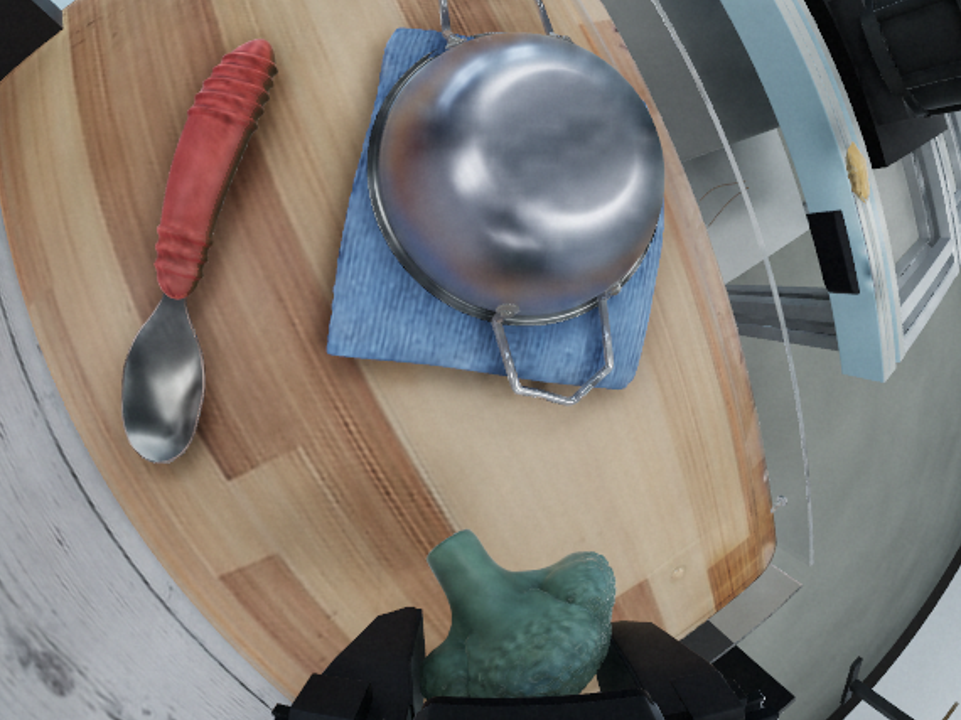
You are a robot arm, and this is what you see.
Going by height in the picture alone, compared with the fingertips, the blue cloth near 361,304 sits higher.
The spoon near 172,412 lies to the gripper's left.
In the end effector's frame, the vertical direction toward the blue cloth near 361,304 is up.
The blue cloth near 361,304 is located 10.5 cm from the end effector's fingertips.
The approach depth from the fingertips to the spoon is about 1.1 cm.
